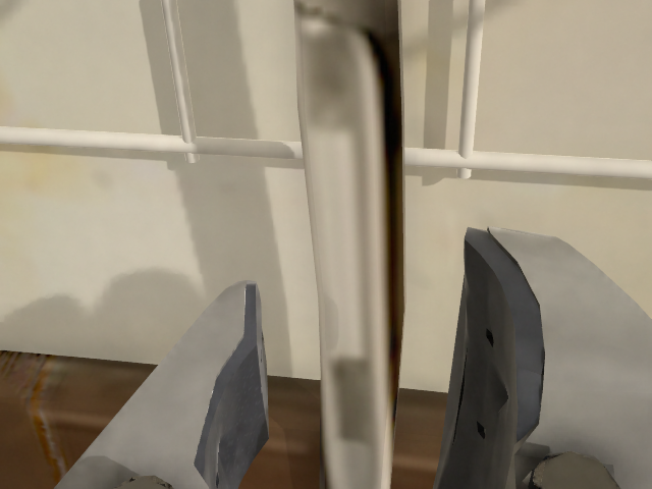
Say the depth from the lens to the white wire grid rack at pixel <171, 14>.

Roughly 15.0 cm from the viewpoint.

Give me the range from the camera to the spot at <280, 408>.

20.3 cm from the camera.

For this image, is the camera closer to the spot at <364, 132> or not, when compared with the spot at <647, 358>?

no

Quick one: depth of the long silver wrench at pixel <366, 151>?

13.3 cm, roughly.

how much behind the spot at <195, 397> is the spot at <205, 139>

Looks like 6.6 cm.

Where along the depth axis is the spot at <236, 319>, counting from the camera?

Approximately 11.0 cm.

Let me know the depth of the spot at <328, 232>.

I'd say 14.4 cm.

